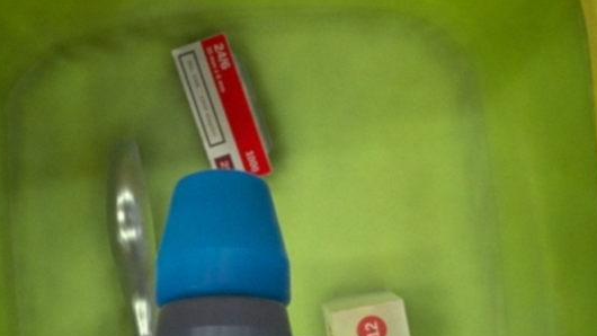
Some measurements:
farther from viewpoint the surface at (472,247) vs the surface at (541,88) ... the surface at (472,247)
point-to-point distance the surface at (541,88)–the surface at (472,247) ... 9.1 cm
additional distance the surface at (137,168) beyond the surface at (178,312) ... 18.3 cm
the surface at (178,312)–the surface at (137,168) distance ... 19.1 cm
